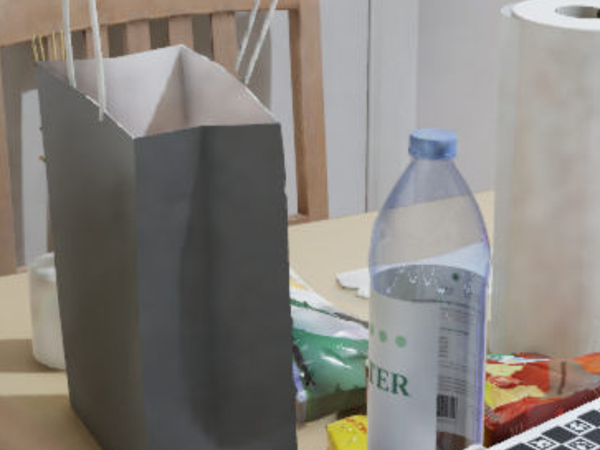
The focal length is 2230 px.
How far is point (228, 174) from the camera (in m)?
1.442
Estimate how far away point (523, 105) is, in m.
1.705
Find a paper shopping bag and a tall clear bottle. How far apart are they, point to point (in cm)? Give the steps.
Paper shopping bag: at (159, 220), depth ≈ 142.4 cm
Tall clear bottle: at (422, 348), depth ≈ 143.0 cm
Difference across the image ≈ 18.6 cm
Depth difference = 143.0 - 142.4 = 0.6 cm
Total distance = √(difference across the image² + depth difference²) = √(18.6² + 0.6²) = 18.6 cm
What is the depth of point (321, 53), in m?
2.758
